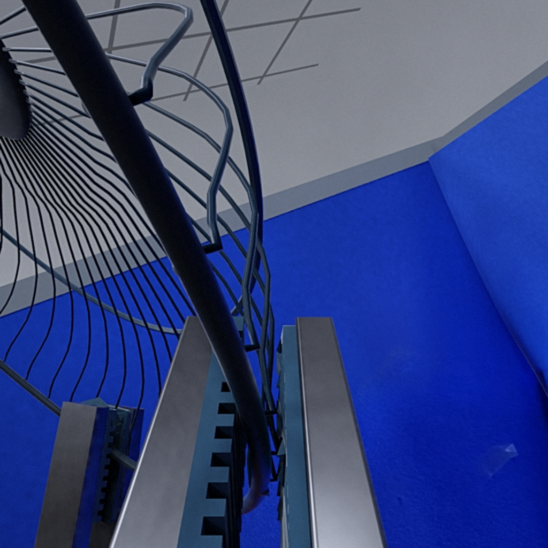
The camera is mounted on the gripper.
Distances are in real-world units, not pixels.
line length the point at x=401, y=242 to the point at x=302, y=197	112 millimeters
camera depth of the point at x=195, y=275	44 millimeters
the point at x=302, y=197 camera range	482 millimeters
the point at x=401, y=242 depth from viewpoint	515 millimeters
